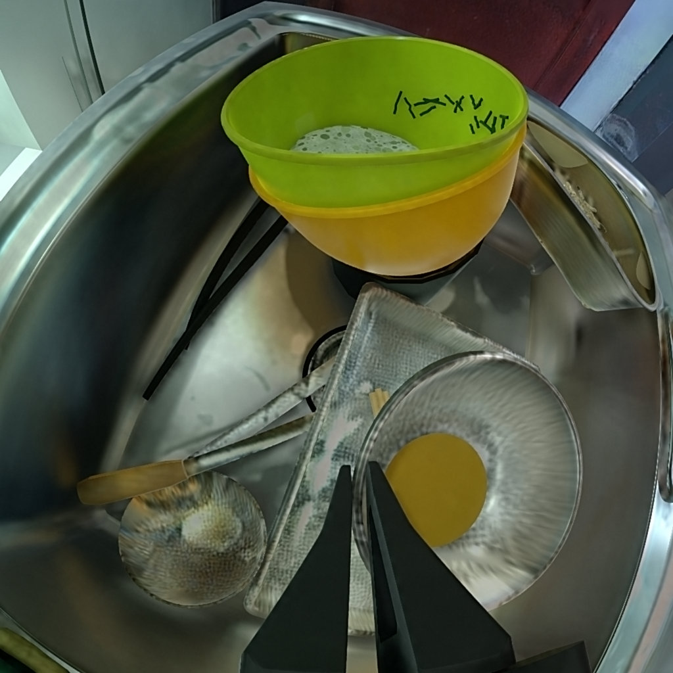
How far is the metal container located at (538, 190) located from the round kitchen utensil located at (188, 522) in cm?
42.5
Work out how far pixel (386, 591) is from the orange plastic bowl located at (467, 208). Answer in cm.
19.2
distance from camera to the wooden handled utensil located at (173, 472) in cm?
21.8
Between the orange plastic bowl located at (467, 208) and pixel (463, 39), which is further from where the shot was taken?
pixel (463, 39)
is pixel (238, 246) behind the round kitchen utensil located at (188, 522) depth-wise
yes
How distant is pixel (275, 141) from pixel (475, 79) in cm?
18.5
